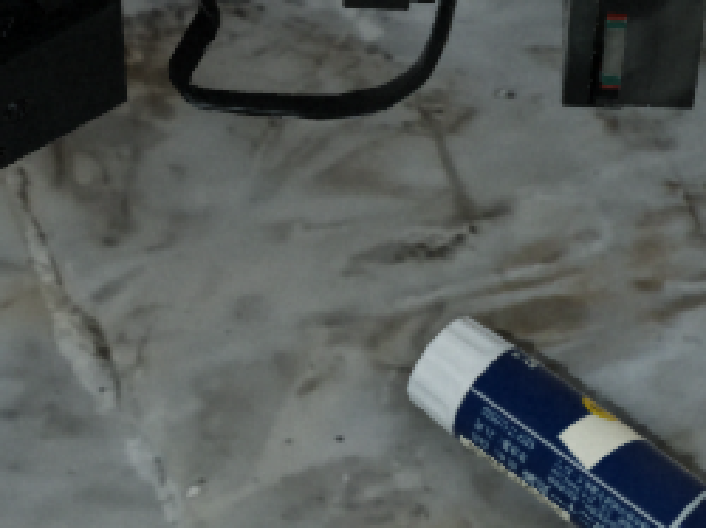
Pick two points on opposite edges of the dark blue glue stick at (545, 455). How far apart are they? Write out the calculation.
Physical size ~ 2.5 cm
Edges: (522, 487), (587, 398)
Size in the image = sqrt((587 - 522)**2 + (487 - 398)**2) = 110 px
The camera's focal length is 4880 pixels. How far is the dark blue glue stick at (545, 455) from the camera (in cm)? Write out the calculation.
Depth = focal length * physical size / size in the image = 4880 * 2.5 / 110 = 110.9 cm
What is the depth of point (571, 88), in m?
1.000
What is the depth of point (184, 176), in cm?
113.9
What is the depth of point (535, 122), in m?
1.149
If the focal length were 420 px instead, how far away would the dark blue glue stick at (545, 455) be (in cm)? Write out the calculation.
Depth = focal length * physical size / size in the image = 420 * 2.5 / 110 = 9.5 cm
